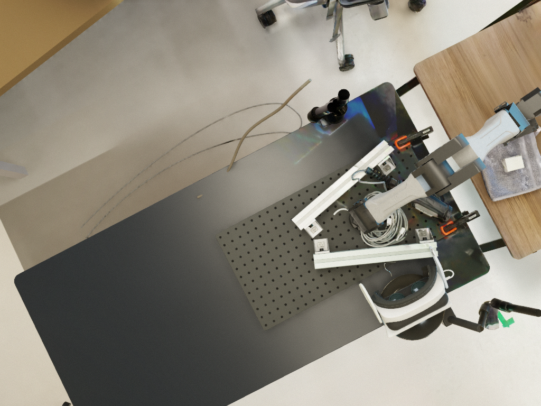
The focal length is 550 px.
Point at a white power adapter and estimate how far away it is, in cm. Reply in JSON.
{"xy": [516, 164], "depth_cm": 152.9}
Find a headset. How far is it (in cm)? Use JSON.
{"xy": [403, 303], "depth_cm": 139.6}
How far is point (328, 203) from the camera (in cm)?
150.3
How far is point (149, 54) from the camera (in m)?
2.375
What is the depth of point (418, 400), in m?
2.243
